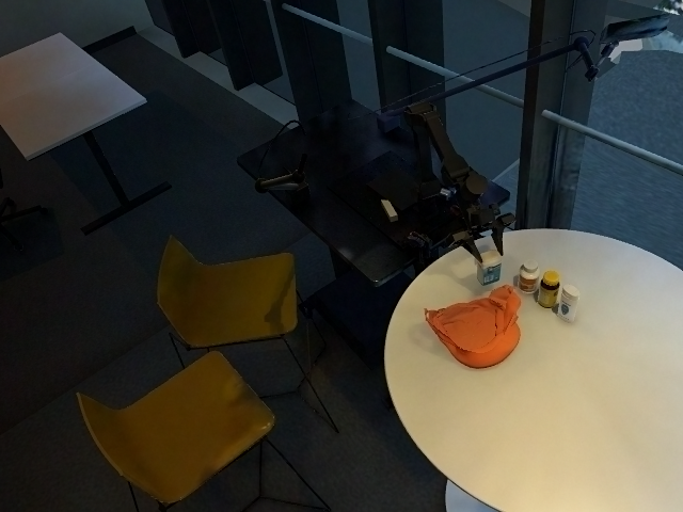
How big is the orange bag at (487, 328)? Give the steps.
True span ~ 20.2 cm
Endpoints: (441, 342), (516, 320)
Apparent span = sqrt((516 - 441)**2 + (342 - 320)**2) = 78 px
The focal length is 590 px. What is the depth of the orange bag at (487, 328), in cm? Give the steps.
Depth = focal length * true span / apparent span = 590 * 20.2 / 78 = 152.8 cm
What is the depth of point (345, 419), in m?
2.645
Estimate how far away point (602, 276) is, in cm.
166.3
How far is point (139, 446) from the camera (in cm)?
186.8
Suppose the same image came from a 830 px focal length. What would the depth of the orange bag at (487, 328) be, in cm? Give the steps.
Depth = focal length * true span / apparent span = 830 * 20.2 / 78 = 214.9 cm
